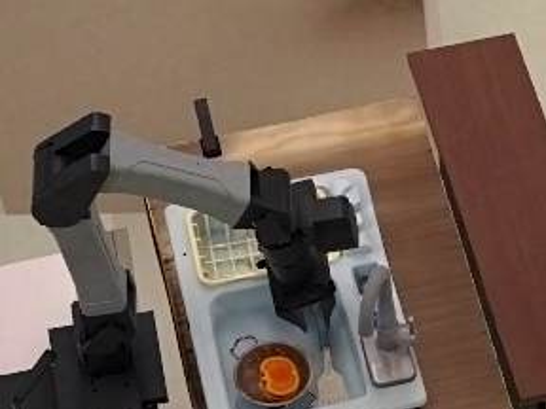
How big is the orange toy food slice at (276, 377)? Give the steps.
True size ≈ 4.7 cm
Edges: (261, 377), (299, 377)
Size in the image = 299 - 261 = 38 px
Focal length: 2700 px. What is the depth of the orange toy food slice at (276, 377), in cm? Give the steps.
Depth = focal length * true size / size in the image = 2700 * 4.7 / 38 = 333.9 cm
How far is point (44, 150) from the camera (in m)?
3.214
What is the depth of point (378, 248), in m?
3.513
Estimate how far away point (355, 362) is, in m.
3.471
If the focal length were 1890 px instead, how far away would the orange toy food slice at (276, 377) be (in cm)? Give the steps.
Depth = focal length * true size / size in the image = 1890 * 4.7 / 38 = 233.8 cm
